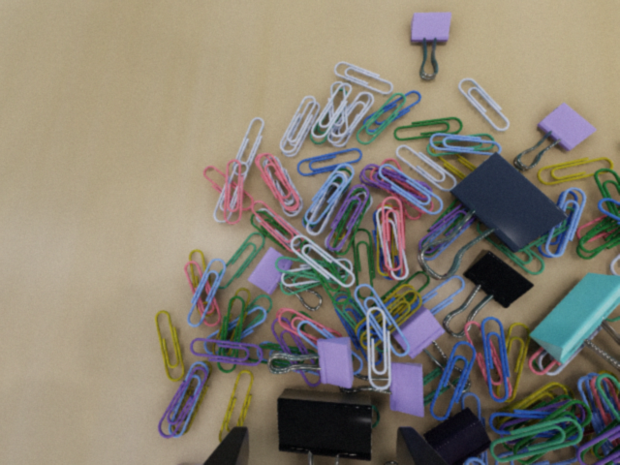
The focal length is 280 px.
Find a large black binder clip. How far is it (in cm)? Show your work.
Position in the image: (333, 431)
Edge pixels: (278, 426), (371, 426)
Apparent size = 371 - 278 = 93 px
Real size ≈ 3.2 cm
Depth = focal length · real size / apparent size = 280 · 3.2 / 93 = 9.6 cm
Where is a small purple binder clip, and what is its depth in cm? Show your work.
Position in the image: (431, 28)
Edge pixels: (431, 12), (431, 80)
Apparent size = 80 - 12 = 68 px
Real size ≈ 3.0 cm
Depth = focal length · real size / apparent size = 280 · 3.0 / 68 = 12.4 cm
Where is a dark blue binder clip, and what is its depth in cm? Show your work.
Position in the image: (498, 183)
Edge pixels: (427, 274), (532, 183)
Apparent size = √((532 - 427)² + (274 - 183)²) = 139 px
Real size ≈ 4.8 cm
Depth = focal length · real size / apparent size = 280 · 4.8 / 139 = 9.7 cm
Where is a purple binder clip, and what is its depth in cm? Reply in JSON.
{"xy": [426, 332], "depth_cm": 10.3}
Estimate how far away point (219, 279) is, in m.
0.113
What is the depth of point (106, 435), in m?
0.113
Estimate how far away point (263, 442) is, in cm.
10.7
